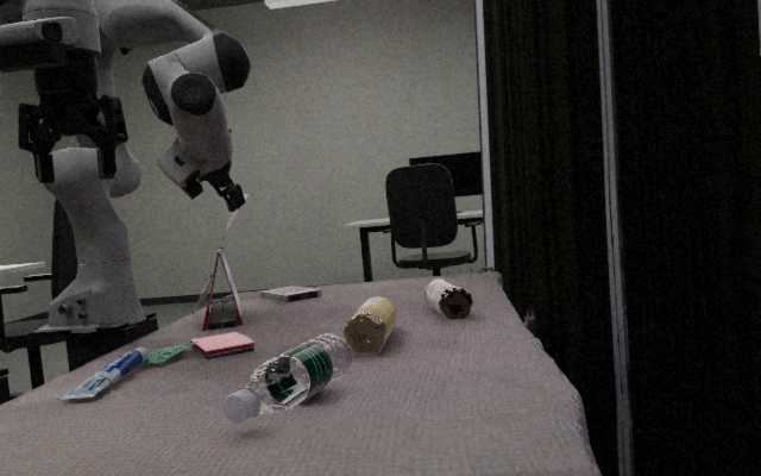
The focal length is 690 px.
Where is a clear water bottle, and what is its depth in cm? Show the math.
Location: (307, 365)
Edges: (284, 352), (309, 397)
Size in the image = √((309 − 284)² + (397 − 352)²) = 51 px
True size ≈ 5.8 cm
Distance = focal length × true size ÷ size in the image = 690 × 5.8 ÷ 51 = 78.5 cm
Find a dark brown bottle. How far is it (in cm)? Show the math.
Location: (442, 301)
Edges: (439, 311), (458, 286)
Size in the image = √((458 − 439)² + (311 − 286)²) = 31 px
True size ≈ 5.5 cm
Distance = focal length × true size ÷ size in the image = 690 × 5.5 ÷ 31 = 122.4 cm
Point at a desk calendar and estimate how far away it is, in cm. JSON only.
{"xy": [203, 296], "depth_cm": 149.1}
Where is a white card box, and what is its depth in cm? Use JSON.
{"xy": [304, 293], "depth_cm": 164.0}
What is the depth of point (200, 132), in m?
1.107
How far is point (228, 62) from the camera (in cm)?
115.6
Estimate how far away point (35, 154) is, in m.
0.902
